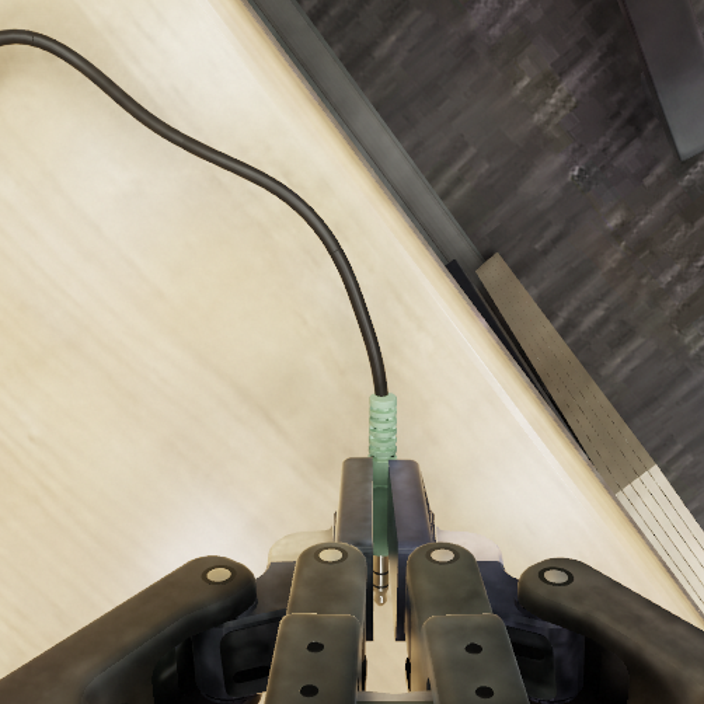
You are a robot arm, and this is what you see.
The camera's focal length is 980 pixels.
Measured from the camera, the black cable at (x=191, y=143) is 18.9 cm away.
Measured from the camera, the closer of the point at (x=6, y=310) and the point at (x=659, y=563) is the point at (x=6, y=310).
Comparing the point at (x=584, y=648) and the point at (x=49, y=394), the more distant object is the point at (x=49, y=394).
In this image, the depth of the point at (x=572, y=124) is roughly 116.9 cm.
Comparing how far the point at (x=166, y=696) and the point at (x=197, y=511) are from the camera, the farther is the point at (x=197, y=511).
